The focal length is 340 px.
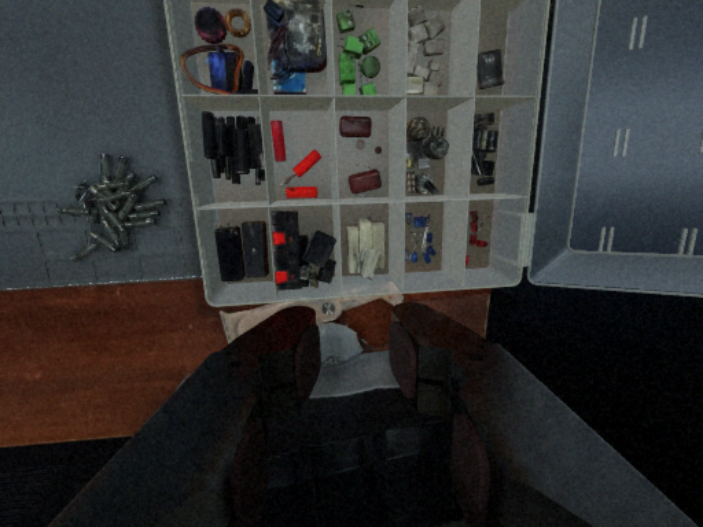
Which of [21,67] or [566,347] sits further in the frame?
[566,347]

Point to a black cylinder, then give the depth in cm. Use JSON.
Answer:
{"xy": [225, 129], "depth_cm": 22.4}

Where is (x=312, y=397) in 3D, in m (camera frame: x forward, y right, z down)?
(0.241, -0.028, 0.096)

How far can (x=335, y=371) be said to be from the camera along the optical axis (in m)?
0.273

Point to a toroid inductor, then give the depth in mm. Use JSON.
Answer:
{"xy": [235, 11], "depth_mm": 213}

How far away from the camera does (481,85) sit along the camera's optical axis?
246 millimetres

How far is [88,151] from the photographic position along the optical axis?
0.758 ft

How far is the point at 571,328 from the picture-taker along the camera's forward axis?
0.794m

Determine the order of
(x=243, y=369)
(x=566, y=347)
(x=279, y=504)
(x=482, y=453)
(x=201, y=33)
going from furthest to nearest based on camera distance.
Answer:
(x=566, y=347) > (x=279, y=504) > (x=201, y=33) > (x=243, y=369) > (x=482, y=453)

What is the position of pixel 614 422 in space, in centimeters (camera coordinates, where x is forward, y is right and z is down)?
(49.6, 38.9, 23.4)

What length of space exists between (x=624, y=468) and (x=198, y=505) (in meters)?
0.099

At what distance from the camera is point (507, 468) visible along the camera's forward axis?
8.1 cm

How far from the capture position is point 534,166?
0.924 metres

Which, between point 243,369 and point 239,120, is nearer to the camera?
point 243,369

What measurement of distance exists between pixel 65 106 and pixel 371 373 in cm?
28.5

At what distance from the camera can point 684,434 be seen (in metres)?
0.477

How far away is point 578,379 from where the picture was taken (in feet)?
1.974

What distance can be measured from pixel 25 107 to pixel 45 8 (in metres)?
0.062

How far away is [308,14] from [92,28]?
13.8 cm

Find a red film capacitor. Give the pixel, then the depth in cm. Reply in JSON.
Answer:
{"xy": [374, 176], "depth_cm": 24.9}
